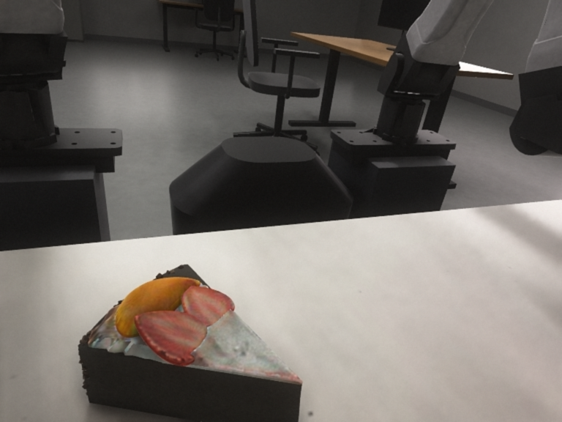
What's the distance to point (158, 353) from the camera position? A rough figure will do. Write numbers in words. Seventeen centimetres
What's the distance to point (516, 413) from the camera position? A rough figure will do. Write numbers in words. Twenty-one centimetres
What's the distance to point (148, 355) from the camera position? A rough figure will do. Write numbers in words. Seventeen centimetres
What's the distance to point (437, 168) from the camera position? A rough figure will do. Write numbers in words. Fifty-seven centimetres
